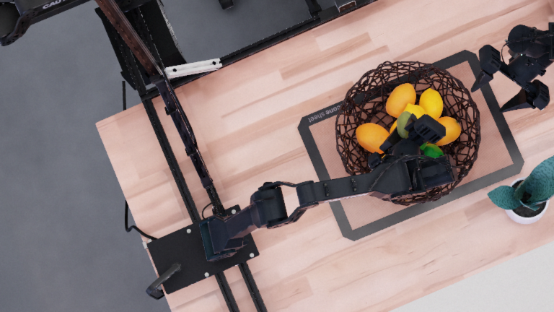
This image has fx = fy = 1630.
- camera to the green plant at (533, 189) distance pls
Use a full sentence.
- The distance from the camera to the green plant at (533, 189) is 3.43 metres.
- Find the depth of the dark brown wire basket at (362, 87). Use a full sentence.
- Along the camera's viewing axis, the dark brown wire basket at (362, 87) is 3.52 metres out.
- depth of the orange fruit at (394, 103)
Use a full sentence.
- From where the picture was taken, the orange fruit at (394, 103) is about 3.53 metres away.
